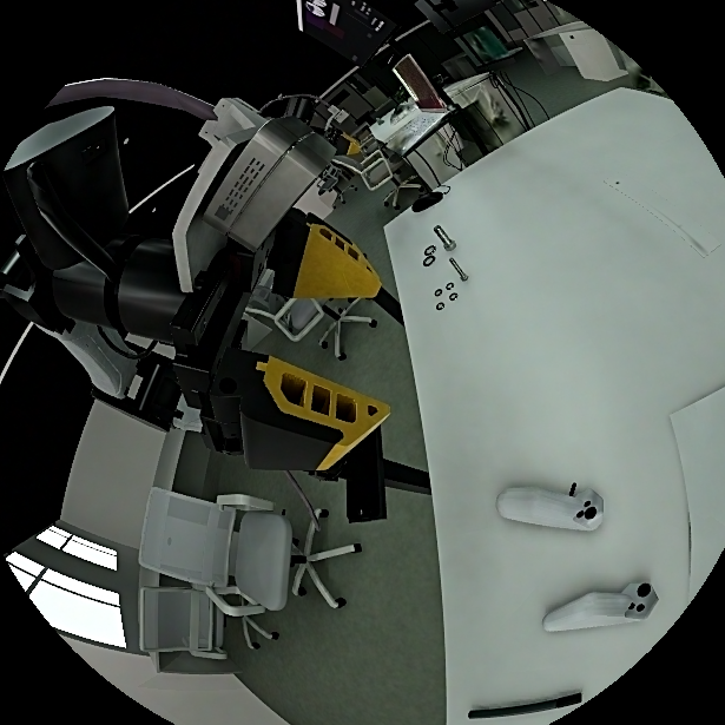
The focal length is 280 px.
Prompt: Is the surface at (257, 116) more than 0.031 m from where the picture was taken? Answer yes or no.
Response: Yes

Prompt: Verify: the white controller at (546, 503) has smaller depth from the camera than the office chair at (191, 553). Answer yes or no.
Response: Yes

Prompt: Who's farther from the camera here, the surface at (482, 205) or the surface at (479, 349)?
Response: surface at (482, 205)

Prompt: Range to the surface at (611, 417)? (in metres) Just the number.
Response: 0.252

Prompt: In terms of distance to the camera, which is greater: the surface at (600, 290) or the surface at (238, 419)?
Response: surface at (600, 290)

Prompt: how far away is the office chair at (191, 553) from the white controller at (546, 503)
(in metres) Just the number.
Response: 1.533

